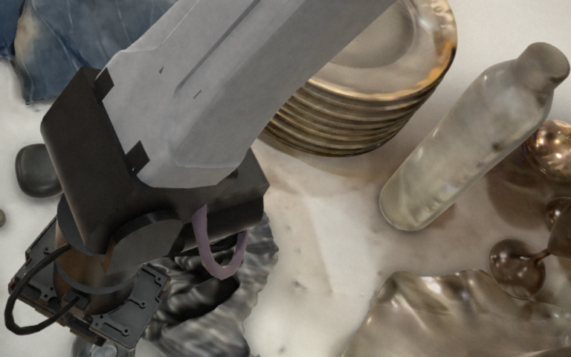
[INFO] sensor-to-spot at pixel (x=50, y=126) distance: 260 mm
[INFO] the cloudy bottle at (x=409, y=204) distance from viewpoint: 683 mm
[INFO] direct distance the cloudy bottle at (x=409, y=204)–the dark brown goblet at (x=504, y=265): 171 mm
